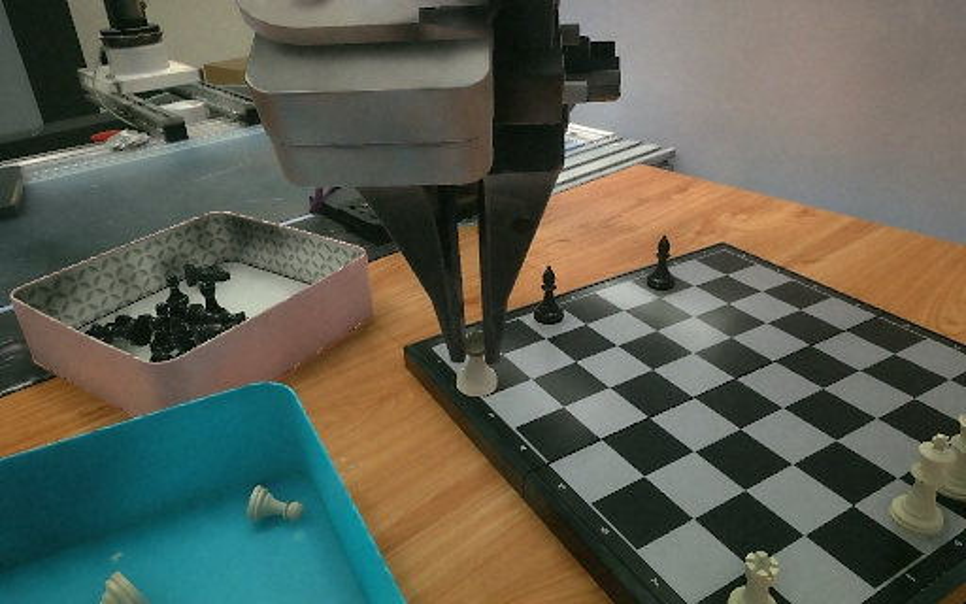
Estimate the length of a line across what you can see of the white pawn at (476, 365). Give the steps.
Physical size ≈ 2.6 cm
Endpoints: (476, 332), (476, 395)
Apparent size = 395 - 332 = 63 px
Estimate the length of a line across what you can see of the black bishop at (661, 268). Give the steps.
Physical size ≈ 3.5 cm
Endpoints: (661, 240), (661, 290)
Apparent size = 290 - 240 = 50 px
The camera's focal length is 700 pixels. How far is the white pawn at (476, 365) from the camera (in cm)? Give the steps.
Distance from the camera = focal length · physical size / apparent size = 700 · 2.6 / 63 = 28.9 cm
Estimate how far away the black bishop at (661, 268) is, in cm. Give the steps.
Distance from the camera = focal length · physical size / apparent size = 700 · 3.5 / 50 = 49.0 cm
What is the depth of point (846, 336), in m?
0.429
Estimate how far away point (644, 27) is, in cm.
81.7
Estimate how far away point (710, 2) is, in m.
0.746
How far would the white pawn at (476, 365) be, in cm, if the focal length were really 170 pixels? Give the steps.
Distance from the camera = focal length · physical size / apparent size = 170 · 2.6 / 63 = 7.0 cm
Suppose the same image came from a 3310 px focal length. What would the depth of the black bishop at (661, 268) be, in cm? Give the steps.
Distance from the camera = focal length · physical size / apparent size = 3310 · 3.5 / 50 = 231.7 cm
